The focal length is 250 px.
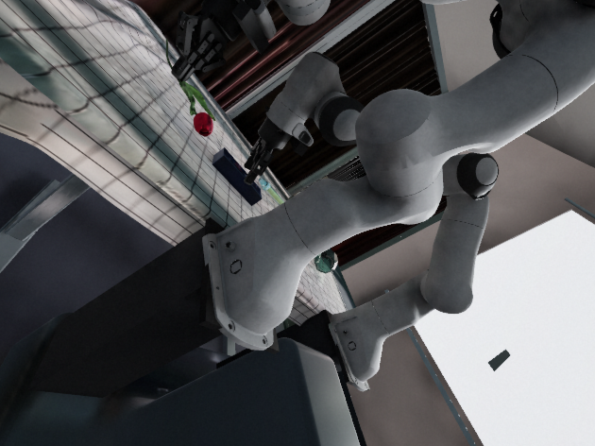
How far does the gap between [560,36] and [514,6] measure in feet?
0.369

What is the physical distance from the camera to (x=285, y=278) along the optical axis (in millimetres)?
392

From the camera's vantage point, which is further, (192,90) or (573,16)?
(192,90)

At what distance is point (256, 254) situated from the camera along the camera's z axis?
0.382m

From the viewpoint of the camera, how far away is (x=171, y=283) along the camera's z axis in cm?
43.3

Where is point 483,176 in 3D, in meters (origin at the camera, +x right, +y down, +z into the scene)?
(0.449, -0.113, 0.616)

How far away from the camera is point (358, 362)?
69.3cm

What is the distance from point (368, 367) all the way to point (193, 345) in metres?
0.464

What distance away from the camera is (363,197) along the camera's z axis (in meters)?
0.425

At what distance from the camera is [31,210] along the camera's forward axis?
73.8cm

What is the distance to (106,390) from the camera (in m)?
0.546

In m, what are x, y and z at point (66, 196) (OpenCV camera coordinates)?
(-0.669, -0.078, 0.731)

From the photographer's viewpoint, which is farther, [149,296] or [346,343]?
[346,343]

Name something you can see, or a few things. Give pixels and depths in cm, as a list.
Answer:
- red tulip [202, 124]: 43.8 cm
- dark blue box [224, 166]: 63.8 cm

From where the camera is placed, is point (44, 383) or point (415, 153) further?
point (44, 383)

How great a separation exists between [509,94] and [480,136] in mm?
62

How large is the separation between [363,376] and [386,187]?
570 mm

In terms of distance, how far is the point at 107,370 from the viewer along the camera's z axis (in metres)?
0.491
